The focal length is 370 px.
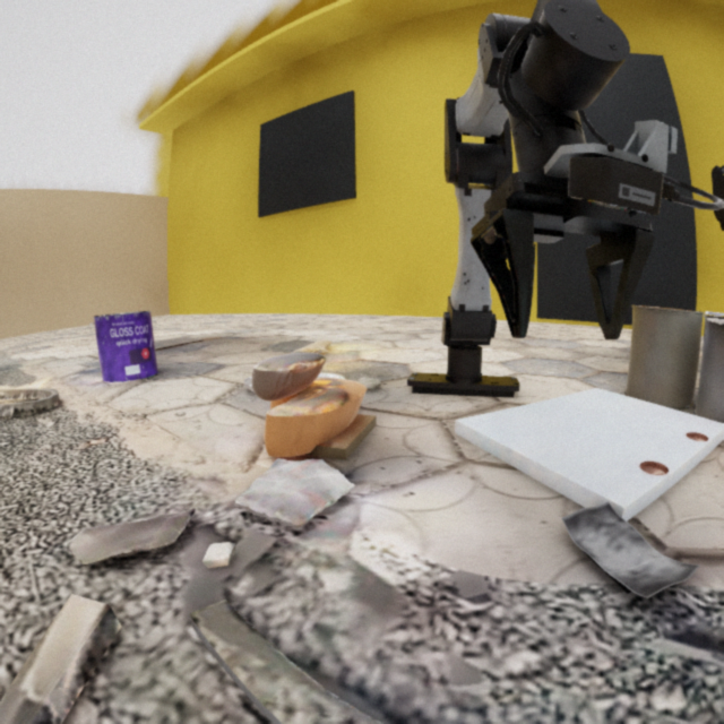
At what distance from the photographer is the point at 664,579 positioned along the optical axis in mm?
147

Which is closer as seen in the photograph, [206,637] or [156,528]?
[206,637]

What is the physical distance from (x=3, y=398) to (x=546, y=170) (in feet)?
3.431

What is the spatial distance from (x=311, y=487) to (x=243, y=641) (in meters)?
0.162

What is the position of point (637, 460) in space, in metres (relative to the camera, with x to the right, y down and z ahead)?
(0.275, 0.099, 0.293)

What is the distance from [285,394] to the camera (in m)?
0.410

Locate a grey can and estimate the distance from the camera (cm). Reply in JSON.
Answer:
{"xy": [658, 370], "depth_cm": 47.7}

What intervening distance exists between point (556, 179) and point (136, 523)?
1.275ft

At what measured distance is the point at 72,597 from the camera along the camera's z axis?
14.0cm

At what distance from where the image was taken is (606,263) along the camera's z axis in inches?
9.13

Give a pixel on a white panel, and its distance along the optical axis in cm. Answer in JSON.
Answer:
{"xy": [613, 450], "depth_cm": 32.4}

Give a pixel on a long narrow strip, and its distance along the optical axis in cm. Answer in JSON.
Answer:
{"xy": [85, 627], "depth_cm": 12.2}

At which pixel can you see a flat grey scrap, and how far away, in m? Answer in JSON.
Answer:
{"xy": [104, 549], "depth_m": 0.201}

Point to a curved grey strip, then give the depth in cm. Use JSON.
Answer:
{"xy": [292, 695], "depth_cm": 11.4}

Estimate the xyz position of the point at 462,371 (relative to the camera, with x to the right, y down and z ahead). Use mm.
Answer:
(171, 16, 623)

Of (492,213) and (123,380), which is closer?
(492,213)

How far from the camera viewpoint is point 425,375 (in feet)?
2.269

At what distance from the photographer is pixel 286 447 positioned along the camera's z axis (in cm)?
39.1

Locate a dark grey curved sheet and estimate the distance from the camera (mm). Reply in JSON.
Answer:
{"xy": [591, 533], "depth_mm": 218}

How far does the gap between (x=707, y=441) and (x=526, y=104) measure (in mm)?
410

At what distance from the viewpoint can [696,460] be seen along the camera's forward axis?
28.3cm

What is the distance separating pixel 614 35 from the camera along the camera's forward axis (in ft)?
0.403

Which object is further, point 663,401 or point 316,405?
point 663,401
